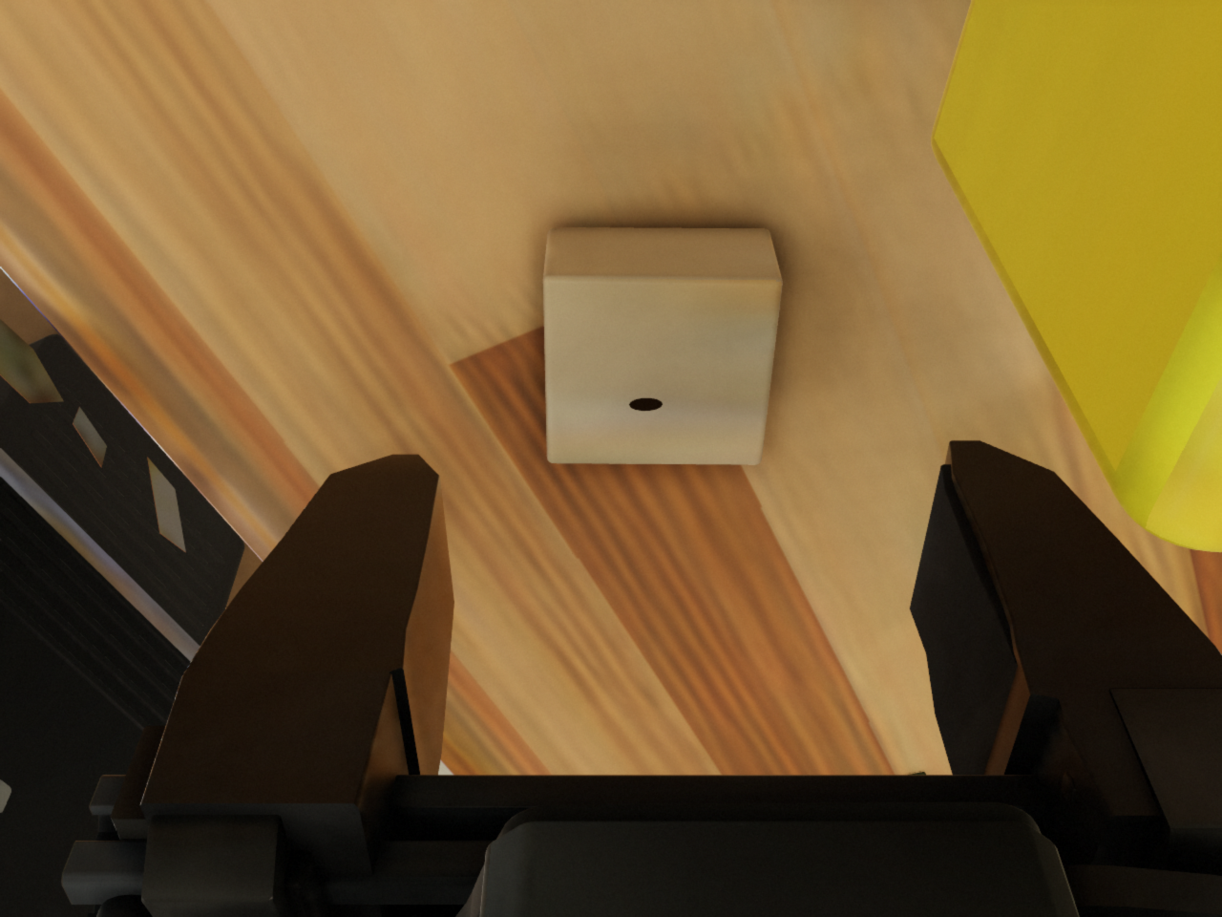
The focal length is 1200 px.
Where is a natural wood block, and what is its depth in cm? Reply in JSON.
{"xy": [647, 306], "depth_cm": 15.0}
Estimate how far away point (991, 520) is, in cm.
11.4
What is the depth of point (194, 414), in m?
0.177
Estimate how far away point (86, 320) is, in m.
0.166
